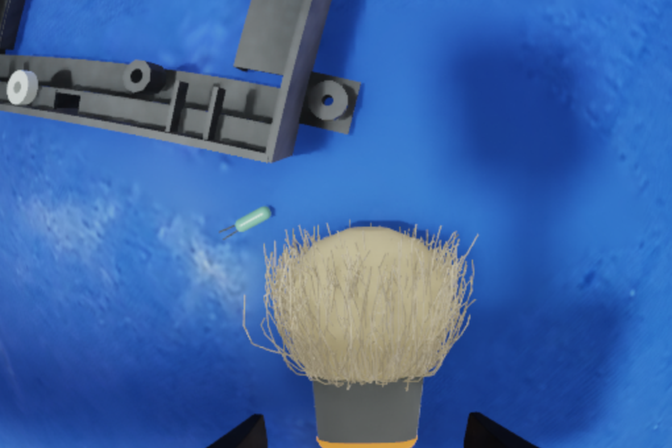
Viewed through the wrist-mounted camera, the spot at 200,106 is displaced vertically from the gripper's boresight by four inches up.
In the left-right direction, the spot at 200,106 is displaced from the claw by two inches to the left.
